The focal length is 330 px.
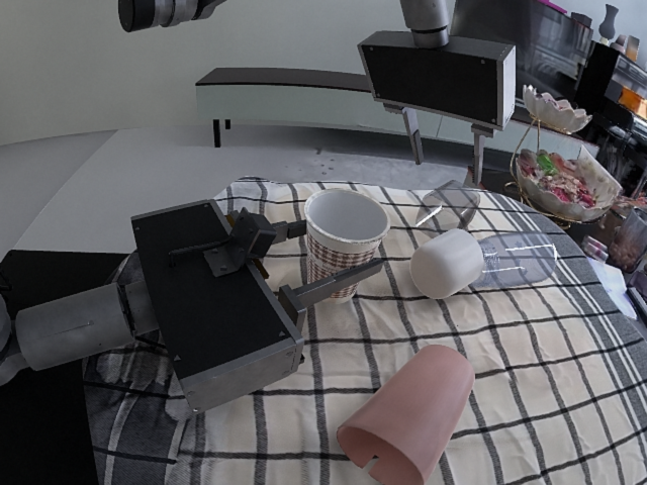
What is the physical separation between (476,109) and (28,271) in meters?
0.840

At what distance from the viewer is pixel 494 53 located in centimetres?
22.6

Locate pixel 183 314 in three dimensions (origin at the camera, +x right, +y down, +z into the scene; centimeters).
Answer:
(-8.5, 4.4, 18.3)

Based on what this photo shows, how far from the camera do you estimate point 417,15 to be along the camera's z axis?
0.233m

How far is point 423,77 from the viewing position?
29.0 centimetres

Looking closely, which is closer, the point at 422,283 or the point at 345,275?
the point at 345,275

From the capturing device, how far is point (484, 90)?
25.2 cm

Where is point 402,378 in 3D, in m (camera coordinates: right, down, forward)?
(0.058, 0.099, 0.220)

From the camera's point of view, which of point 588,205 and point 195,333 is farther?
point 588,205

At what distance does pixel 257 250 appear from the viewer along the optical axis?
221mm

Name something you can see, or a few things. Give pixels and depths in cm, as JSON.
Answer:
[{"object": "checked paper cup", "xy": [344, 217], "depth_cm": 31.1}, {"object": "white bottle cap", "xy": [450, 257], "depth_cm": 31.9}, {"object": "clear plastic bottle", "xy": [537, 253], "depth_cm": 33.9}, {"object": "clear cup", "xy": [456, 203], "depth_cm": 40.2}, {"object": "pink plastic cup", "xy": [391, 419], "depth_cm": 18.2}, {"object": "tiered serving stand", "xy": [559, 190], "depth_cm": 61.2}]

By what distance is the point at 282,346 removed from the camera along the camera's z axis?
18.2 centimetres

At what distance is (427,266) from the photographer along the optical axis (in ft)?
1.086

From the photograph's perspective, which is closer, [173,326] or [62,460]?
[173,326]

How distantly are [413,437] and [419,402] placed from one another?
2.7 cm

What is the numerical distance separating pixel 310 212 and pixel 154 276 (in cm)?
14.1

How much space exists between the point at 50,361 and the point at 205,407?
0.365ft

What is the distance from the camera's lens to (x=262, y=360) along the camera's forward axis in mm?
174
